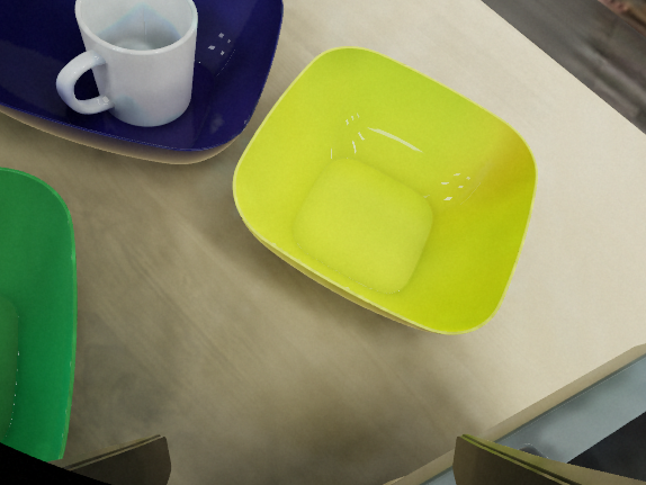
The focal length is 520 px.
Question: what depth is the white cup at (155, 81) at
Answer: 36.4 cm

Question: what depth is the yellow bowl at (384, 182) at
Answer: 44.5 cm

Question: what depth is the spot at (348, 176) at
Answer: 44.0 cm

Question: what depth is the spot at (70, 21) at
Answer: 41.3 cm

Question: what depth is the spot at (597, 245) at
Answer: 47.6 cm

